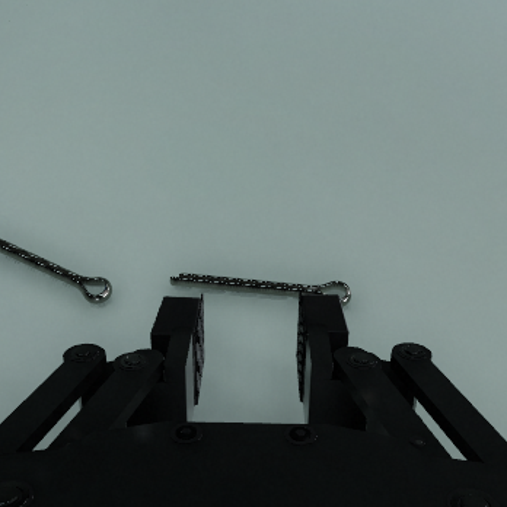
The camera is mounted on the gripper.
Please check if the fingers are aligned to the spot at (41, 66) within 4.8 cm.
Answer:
No
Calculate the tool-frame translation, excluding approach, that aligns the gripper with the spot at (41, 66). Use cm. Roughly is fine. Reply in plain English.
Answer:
Aligning the claw with the spot at (41, 66) in the gripper's own frame takes 8 cm to the left and 4 cm up.
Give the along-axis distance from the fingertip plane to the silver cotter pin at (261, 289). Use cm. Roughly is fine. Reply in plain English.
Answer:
Ignoring sideways offset, the silver cotter pin at (261, 289) is ahead of the fingertips along the gripper's pointing direction by 4 cm.
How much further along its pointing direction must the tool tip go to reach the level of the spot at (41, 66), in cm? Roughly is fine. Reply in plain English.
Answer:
Only counting the approach direction, the spot at (41, 66) is forward of the fingertip plane by 13 cm.
